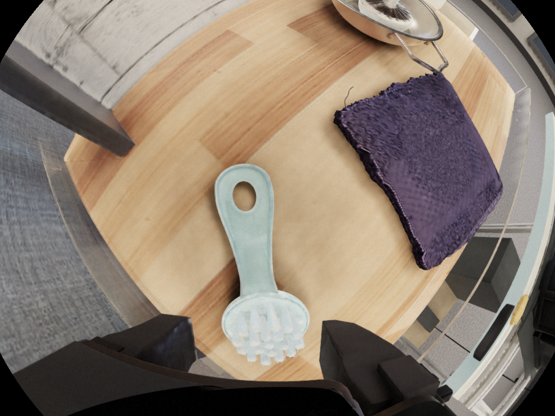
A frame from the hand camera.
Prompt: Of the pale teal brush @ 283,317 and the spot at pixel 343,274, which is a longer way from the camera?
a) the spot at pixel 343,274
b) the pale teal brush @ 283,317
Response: a

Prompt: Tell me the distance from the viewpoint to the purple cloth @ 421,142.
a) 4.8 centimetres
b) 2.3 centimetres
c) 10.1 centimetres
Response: c

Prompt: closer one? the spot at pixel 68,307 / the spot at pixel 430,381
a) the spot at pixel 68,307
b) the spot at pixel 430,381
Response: b

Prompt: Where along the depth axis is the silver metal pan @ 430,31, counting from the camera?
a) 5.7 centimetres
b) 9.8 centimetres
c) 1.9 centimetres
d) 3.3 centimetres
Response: b

